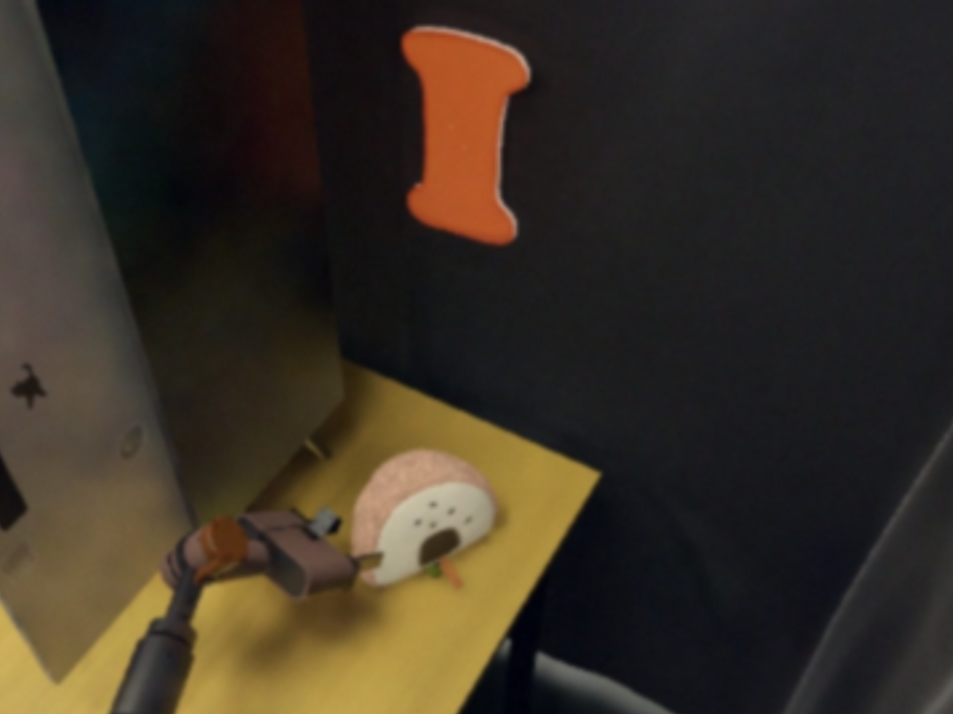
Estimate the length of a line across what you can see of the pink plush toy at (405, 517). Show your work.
True span ≈ 20.6 cm
Endpoints: (354, 516), (494, 520)
Apparent span = √((494 - 354)² + (520 - 516)²) = 140 px
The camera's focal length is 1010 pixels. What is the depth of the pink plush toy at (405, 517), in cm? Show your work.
Depth = focal length · true span / apparent span = 1010 · 20.6 / 140 = 148.6 cm
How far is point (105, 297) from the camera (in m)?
1.00
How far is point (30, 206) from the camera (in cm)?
86.9
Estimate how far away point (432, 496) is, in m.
1.38
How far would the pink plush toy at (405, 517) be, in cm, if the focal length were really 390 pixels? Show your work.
Depth = focal length · true span / apparent span = 390 · 20.6 / 140 = 57.4 cm
